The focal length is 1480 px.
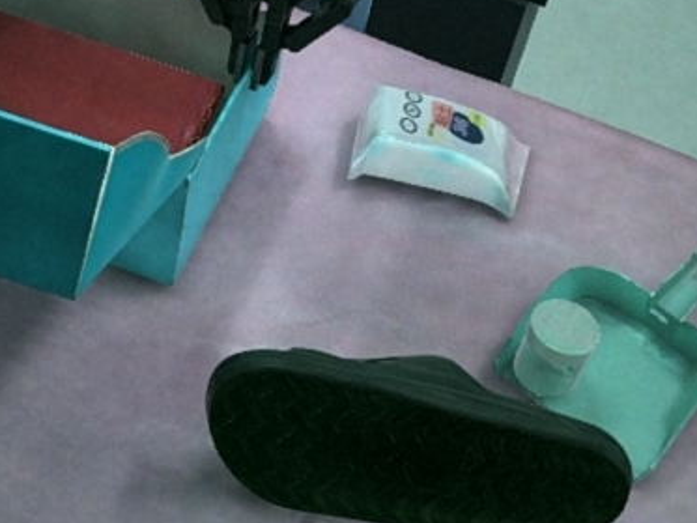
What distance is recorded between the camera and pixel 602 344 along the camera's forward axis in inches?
42.09

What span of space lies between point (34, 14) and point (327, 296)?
0.337 meters

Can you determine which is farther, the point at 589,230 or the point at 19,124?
the point at 589,230

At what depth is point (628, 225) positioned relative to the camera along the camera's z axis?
3.818 feet

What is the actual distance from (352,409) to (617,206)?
38.1 centimetres

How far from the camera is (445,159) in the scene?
1.121 metres

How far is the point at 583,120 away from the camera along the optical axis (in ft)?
4.061

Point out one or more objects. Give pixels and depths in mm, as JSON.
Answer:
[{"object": "white pack", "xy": [438, 141], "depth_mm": 1120}, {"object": "black slipper", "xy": [522, 456], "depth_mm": 912}, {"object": "small round jar", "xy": [531, 374], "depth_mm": 1016}]

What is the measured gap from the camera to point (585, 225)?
45.47 inches

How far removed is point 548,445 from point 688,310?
0.213m

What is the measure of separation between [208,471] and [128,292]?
0.507 ft

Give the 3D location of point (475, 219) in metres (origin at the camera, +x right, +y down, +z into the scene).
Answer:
(0.098, -0.032, 1.135)

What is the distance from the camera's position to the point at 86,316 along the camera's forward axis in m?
1.008

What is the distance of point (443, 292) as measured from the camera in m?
1.081

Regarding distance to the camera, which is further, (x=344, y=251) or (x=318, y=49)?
(x=318, y=49)

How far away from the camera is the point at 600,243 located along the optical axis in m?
1.144

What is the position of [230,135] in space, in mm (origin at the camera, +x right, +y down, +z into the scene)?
(-84, -90, 1057)
